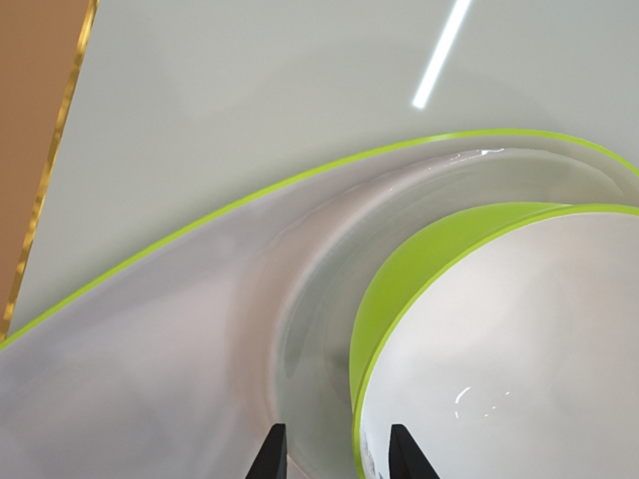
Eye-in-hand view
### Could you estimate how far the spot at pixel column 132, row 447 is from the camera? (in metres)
0.183

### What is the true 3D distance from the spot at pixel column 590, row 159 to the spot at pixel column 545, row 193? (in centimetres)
2.3

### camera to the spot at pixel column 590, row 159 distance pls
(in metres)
0.151

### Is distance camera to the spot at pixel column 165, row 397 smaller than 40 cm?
yes

